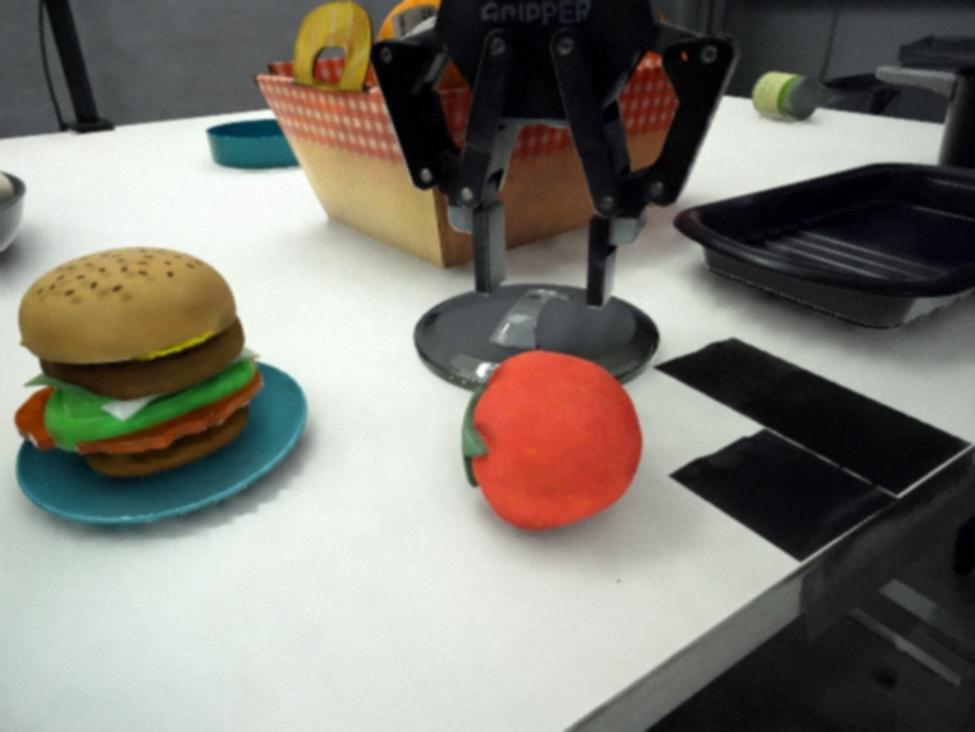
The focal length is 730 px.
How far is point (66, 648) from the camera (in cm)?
18.5
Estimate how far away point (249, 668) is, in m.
0.179
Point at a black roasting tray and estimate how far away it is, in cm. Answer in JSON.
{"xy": [843, 241], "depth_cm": 44.0}
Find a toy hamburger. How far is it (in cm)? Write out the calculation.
Pixel: (163, 359)
Edge pixels: (138, 247), (138, 475)
Size in the image = 475 - 247 = 228 px
Actual size: about 7.5 cm
Distance = focal length * actual size / size in the image = 730 * 7.5 / 228 = 24.0 cm
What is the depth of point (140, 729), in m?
0.164
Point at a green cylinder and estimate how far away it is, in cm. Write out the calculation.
Pixel: (789, 99)
Edge pixels: (752, 92), (819, 101)
Size in the image = sqrt((819 - 752)^2 + (101 - 92)^2) = 68 px
Actual size: about 7.3 cm
Distance = focal length * actual size / size in the image = 730 * 7.3 / 68 = 78.4 cm
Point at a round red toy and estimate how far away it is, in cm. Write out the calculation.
Pixel: (527, 438)
Edge pixels: (463, 466), (634, 408)
Size in the image = sqrt((634 - 463)^2 + (466 - 408)^2) = 181 px
Actual size: about 5.4 cm
Distance = focal length * actual size / size in the image = 730 * 5.4 / 181 = 21.8 cm
